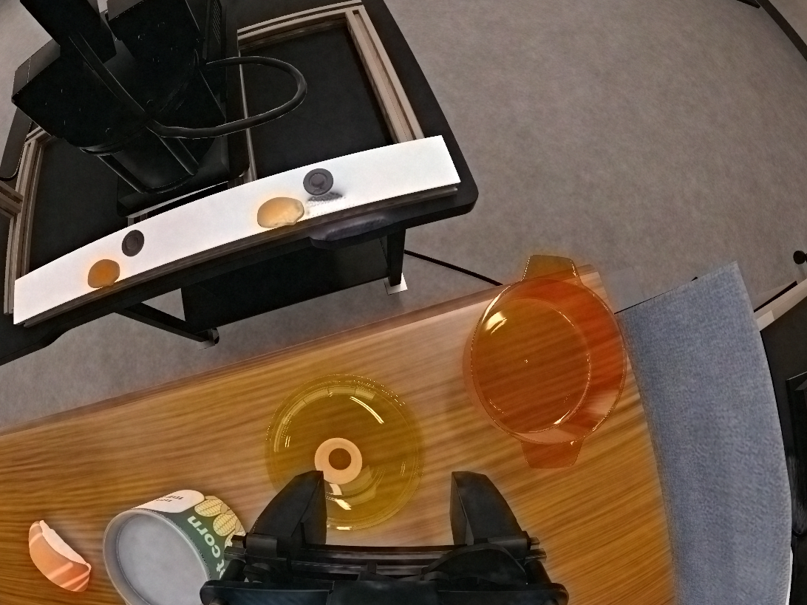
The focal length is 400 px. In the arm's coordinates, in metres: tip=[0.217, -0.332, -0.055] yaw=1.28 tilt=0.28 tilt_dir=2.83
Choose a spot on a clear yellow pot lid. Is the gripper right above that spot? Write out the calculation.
Clear yellow pot lid: at (364, 475)
Going straight down, the gripper lands at: (388, 478)
Gap right in the image ≈ -0.012 m
Gap up in the image ≈ 0.003 m
Image right, in the arm's axes = (cos(yaw), sin(yaw)) = (cos(1.28), sin(1.28)) = (0.287, 0.958)
Image up, in the arm's axes = (-sin(yaw), cos(yaw)) = (-0.958, 0.287)
Move = gap right × image right + gap up × image up = -0.012 × (0.287, 0.958) + 0.003 × (-0.958, 0.287) = (-0.006, -0.011) m
Target = tip + move = (0.217, -0.332) + (-0.006, -0.011) = (0.211, -0.343) m
Distance to move = √((-0.006)² + (-0.011)²) = 0.013 m
Lined up (within 0.02 m)? 0.013 < 0.02, so yes
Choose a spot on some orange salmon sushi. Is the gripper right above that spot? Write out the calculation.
Orange salmon sushi: at (64, 570)
Going straight down, the gripper lands at: (388, 478)
Gap right in the image ≈ -0.222 m
Gap up in the image ≈ -0.098 m
Image right, in the arm's axes = (cos(yaw), sin(yaw)) = (cos(1.28), sin(1.28)) = (0.287, 0.958)
Image up, in the arm's axes = (-sin(yaw), cos(yaw)) = (-0.958, 0.287)
Move = gap right × image right + gap up × image up = -0.222 × (0.287, 0.958) + (-0.098) × (-0.958, 0.287) = (0.030, -0.241) m
Target = tip + move = (0.217, -0.332) + (0.030, -0.241) = (0.247, -0.573) m
Distance to move = √(0.030² + (-0.241)²) = 0.243 m
Lined up (within 0.02 m)? 0.243 ≥ 0.02, so no
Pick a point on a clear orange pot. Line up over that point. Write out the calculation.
Clear orange pot: at (516, 360)
Going straight down, the gripper lands at: (388, 478)
Gap right in the image ≈ 0.072 m
Gap up in the image ≈ 0.061 m
Image right, in the arm's axes = (cos(yaw), sin(yaw)) = (cos(1.28), sin(1.28)) = (0.287, 0.958)
Image up, in the arm's axes = (-sin(yaw), cos(yaw)) = (-0.958, 0.287)
Move = gap right × image right + gap up × image up = 0.072 × (0.287, 0.958) + 0.061 × (-0.958, 0.287) = (-0.038, 0.086) m
Target = tip + move = (0.217, -0.332) + (-0.038, 0.086) = (0.179, -0.246) m
Distance to move = √((-0.038)² + 0.086²) = 0.094 m
Lined up before the move (within 0.02 m)? 0.094 ≥ 0.02, so no
